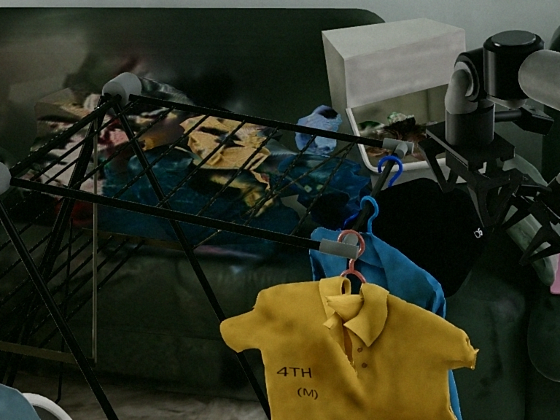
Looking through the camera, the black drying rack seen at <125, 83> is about 251 cm away.
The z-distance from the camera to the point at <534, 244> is 177 cm.
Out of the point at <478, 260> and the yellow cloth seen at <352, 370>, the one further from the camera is the point at <478, 260>.
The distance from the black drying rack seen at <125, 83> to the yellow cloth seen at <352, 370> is 93 cm.
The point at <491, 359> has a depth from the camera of 254 cm.
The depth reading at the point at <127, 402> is 301 cm.
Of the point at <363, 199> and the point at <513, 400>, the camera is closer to the point at <363, 199>.
